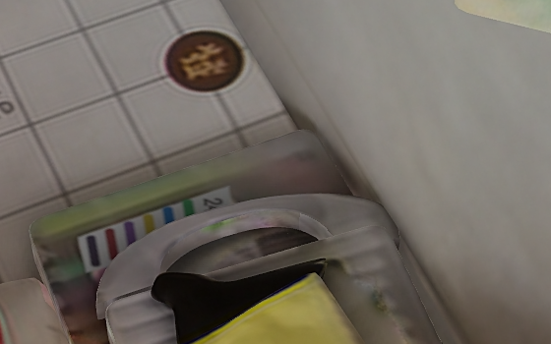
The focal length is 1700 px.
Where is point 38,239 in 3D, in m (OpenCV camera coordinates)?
(-0.116, 0.033, 0.839)

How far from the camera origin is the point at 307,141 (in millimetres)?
876

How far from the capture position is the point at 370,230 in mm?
818

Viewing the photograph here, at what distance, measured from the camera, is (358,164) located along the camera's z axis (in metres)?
0.84

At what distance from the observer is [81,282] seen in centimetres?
82.6

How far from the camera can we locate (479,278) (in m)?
0.74

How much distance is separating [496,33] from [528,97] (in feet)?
0.09

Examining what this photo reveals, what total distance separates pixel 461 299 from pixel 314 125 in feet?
0.50

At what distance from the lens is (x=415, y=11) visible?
0.70 metres

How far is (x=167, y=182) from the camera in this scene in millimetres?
860

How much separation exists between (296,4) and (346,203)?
4.02 inches

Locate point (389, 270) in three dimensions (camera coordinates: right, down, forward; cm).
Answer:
(5.4, 4.7, 80.6)

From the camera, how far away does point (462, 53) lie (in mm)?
672

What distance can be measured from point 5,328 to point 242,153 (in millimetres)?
180

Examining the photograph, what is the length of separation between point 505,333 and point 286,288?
4.04 inches

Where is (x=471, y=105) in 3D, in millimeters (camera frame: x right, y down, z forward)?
(79, -27, 683)

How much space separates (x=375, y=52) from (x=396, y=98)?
0.02 meters

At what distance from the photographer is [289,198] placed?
83.1 centimetres
